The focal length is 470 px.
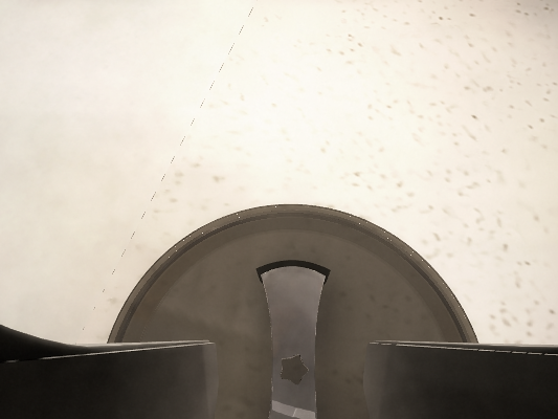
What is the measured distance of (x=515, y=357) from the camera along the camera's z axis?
4.1 centimetres

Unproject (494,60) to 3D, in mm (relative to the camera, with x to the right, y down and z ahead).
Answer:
(89, -61, 195)

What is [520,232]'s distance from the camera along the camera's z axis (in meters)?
0.16

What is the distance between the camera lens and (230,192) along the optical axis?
0.553 ft

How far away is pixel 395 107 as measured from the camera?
0.606 ft

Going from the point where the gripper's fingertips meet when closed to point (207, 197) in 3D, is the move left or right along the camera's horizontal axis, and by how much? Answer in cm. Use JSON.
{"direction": "left", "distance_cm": 2.8}

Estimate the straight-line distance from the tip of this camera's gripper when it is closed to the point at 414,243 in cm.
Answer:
7.9

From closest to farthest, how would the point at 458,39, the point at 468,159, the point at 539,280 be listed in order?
1. the point at 539,280
2. the point at 468,159
3. the point at 458,39

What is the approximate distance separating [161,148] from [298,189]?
0.178ft

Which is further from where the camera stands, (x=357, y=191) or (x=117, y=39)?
(x=117, y=39)

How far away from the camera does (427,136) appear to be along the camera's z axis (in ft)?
0.59

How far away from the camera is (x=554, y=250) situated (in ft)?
0.52

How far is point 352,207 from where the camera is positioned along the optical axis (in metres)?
0.17

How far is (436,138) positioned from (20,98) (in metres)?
0.16

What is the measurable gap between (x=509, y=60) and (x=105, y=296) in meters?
0.18

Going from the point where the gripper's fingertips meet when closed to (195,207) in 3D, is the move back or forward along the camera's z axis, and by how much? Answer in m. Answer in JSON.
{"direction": "forward", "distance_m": 0.069}

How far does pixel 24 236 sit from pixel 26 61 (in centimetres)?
8.1

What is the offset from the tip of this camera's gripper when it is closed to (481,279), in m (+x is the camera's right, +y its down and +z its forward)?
(0.063, -0.009, 0.057)

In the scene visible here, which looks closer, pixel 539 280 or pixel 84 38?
pixel 539 280

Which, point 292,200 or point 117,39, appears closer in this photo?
point 292,200

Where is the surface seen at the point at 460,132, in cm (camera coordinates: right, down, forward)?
(6.9, -2.9, 17.9)

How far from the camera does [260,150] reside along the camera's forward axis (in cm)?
17.6

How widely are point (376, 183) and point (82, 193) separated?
4.16 inches

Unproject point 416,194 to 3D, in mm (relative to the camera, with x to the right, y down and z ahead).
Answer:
(49, -5, 168)

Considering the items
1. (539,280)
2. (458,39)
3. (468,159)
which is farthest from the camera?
(458,39)

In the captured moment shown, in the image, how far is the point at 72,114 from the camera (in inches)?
7.24

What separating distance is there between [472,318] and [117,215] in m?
0.12
